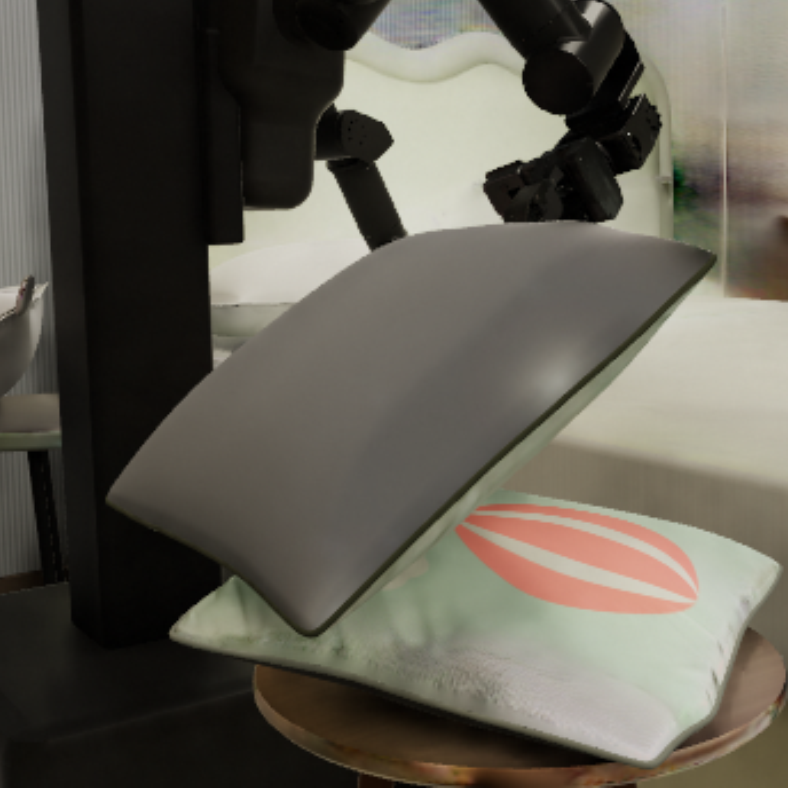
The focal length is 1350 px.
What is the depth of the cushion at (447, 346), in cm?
102.9
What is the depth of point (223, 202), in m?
1.691
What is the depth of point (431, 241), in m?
1.148
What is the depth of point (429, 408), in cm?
96.2
